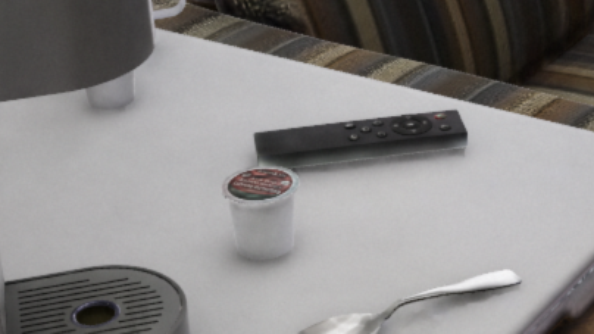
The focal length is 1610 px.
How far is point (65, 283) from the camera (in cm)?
95.9
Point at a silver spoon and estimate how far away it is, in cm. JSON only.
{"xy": [333, 327], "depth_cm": 94.7}
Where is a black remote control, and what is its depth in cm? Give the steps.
Pixel: (356, 134)
Edges: (256, 152), (464, 127)
Size in the image = sqrt((464 - 256)^2 + (152 - 127)^2) = 209 px
Actual size ≈ 14.9 cm
Depth = focal length * actual size / size in the image = 1610 * 14.9 / 209 = 114.8 cm
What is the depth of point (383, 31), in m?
1.60
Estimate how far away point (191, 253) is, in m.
1.04
